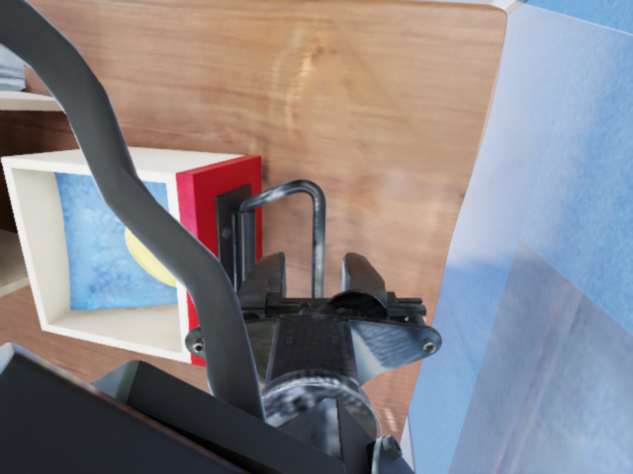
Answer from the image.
Question: Does pixel (x=285, y=317) appear deeper in the image than pixel (x=335, y=45)?
Answer: No

Question: I'd like the distance from the camera to pixel (x=435, y=131). Answer in centimeters. Digits only.
Answer: 22.8

Question: Relative to the camera, is pixel (x=60, y=270) nearer than pixel (x=325, y=457)?
Answer: No

Question: What's the range from the camera to the open drawer seen at (x=131, y=331)? Answer in centimeters. Digits only.
Answer: 24.1

Question: Does the camera see pixel (x=62, y=343) from a shorter distance than pixel (x=443, y=167)?
Answer: No

